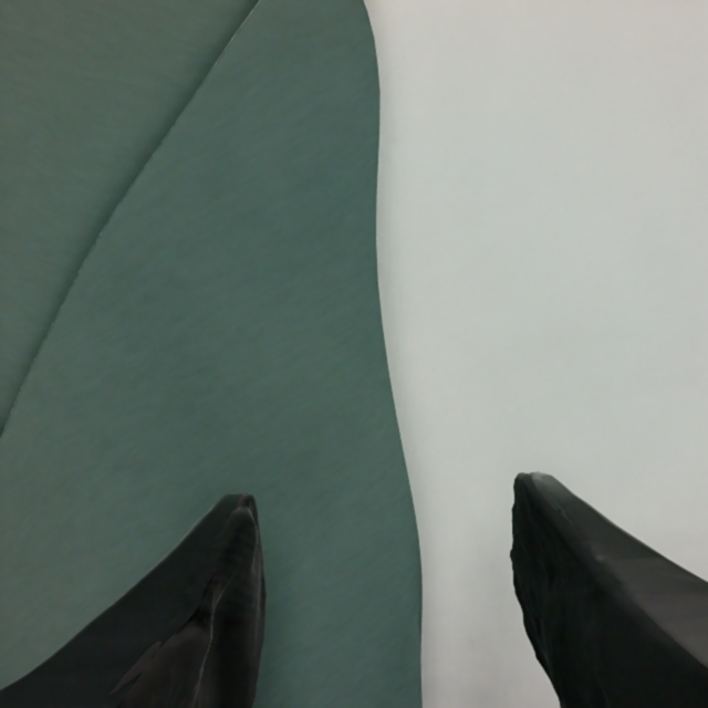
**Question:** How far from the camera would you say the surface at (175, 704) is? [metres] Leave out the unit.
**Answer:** 0.072

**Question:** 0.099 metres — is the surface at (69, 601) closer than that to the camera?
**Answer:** no

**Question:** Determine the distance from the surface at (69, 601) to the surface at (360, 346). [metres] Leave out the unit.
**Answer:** 0.089

